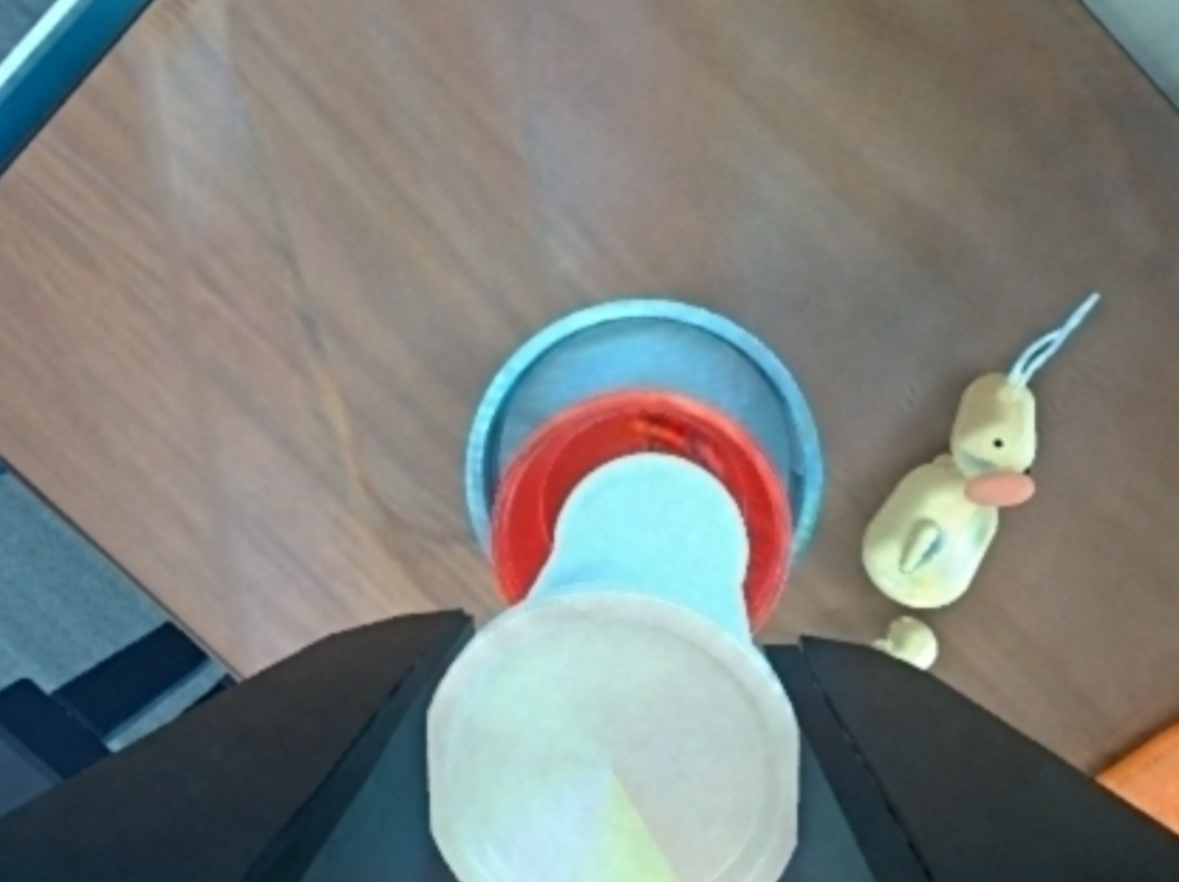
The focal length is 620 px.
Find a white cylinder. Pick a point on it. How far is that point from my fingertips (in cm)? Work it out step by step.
Where the fingertips would meet: pixel (621, 696), depth ≈ 6.3 cm
White cylinder: pixel (626, 705), depth ≈ 4.7 cm
Ahead = object depth - fingertip depth = 4.7 - 6.3 = -1.6 cm
Right of the fingertips ≈ 0.1 cm
Down from the fingertips ≈ -0.8 cm
Distance = sqrt(ahead^2 + right^2 + down^2) = sqrt((-1.6)^2 + 0.1^2 + (-0.8)^2) = 1.8 cm
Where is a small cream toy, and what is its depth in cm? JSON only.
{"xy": [934, 518], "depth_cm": 16.8}
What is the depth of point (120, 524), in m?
0.194
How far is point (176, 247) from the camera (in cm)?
18.7
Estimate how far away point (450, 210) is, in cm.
18.6
